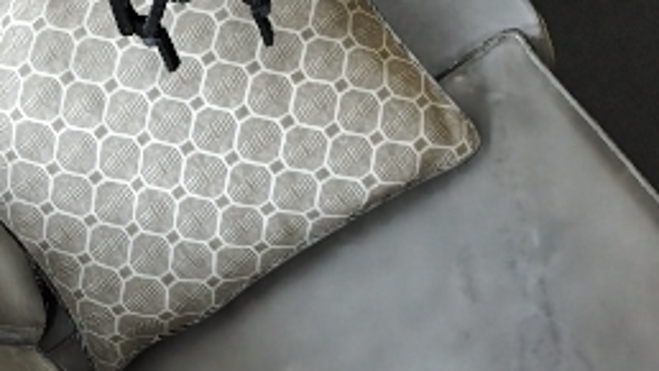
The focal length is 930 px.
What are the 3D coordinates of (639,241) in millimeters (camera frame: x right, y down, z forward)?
(303, 55, 886)

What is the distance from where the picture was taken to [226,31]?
37.01 inches

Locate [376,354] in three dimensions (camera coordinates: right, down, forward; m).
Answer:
(0.049, 0.170, 0.935)

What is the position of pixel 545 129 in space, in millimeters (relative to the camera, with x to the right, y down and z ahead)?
(228, -59, 967)

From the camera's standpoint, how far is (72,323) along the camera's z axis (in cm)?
106.0

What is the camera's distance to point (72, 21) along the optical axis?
95.7cm

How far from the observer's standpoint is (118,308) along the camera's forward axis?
988 mm

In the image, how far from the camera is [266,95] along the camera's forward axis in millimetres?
928

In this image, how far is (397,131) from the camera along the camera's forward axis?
940 millimetres

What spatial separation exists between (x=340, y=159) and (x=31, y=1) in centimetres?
35.6

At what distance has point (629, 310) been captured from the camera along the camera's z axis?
85.7 centimetres

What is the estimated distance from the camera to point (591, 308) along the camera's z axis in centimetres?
86.8

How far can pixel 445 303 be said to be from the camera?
0.925 metres
